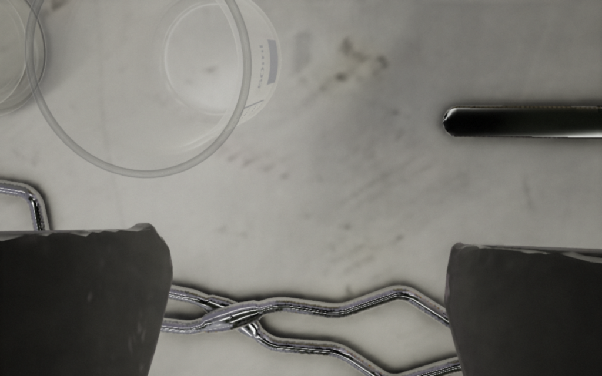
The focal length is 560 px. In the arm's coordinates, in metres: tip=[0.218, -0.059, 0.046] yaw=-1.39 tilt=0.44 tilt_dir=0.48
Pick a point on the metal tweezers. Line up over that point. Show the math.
Metal tweezers: pixel (566, 123)
Where the gripper would land: (341, 146)
Offset right in the picture: about 0.066 m
Offset up in the picture: about 0.009 m
Picture right, in the arm's axes = (cos(yaw), sin(yaw)) = (cos(-1.39), sin(-1.39)) = (0.180, -0.984)
Picture up, in the arm's axes = (-sin(yaw), cos(yaw)) = (0.984, 0.180)
Move = offset right * picture right + offset up * picture up = 0.066 * (0.180, -0.984) + 0.009 * (0.984, 0.180) = (0.021, -0.063) m
Target = tip + move = (0.218, -0.059) + (0.021, -0.063) = (0.239, -0.122) m
Distance to move = sqrt(0.021^2 + (-0.063)^2) = 0.066 m
Lined up before moving (within 0.02 m)? 0.066 >= 0.02, so no
